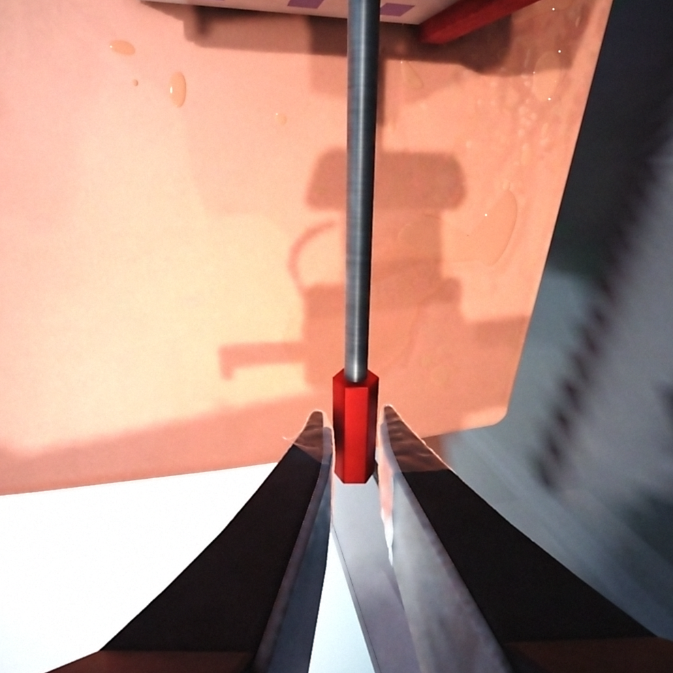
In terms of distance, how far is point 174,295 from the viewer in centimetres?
21.7

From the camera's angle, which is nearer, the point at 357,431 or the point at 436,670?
the point at 436,670

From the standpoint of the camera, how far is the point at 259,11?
0.589ft

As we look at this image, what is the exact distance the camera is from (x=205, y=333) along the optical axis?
0.229 m

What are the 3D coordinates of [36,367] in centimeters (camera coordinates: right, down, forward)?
(-15.2, 1.6, 21.2)

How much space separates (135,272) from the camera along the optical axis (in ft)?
0.679

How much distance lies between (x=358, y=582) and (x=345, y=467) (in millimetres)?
689

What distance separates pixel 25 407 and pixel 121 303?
7.7 centimetres

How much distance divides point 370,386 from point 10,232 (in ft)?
0.627

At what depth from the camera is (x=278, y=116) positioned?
0.197 metres

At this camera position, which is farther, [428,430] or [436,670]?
[428,430]

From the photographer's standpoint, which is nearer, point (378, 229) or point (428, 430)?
point (378, 229)

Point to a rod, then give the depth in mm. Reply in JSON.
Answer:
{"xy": [359, 451], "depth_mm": 92}

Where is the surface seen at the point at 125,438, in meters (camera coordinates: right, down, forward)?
(-0.122, 0.059, 0.241)

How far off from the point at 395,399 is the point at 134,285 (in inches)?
6.87

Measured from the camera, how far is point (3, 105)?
0.168 meters

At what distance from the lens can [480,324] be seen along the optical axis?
0.918 feet

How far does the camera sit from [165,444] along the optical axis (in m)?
0.249
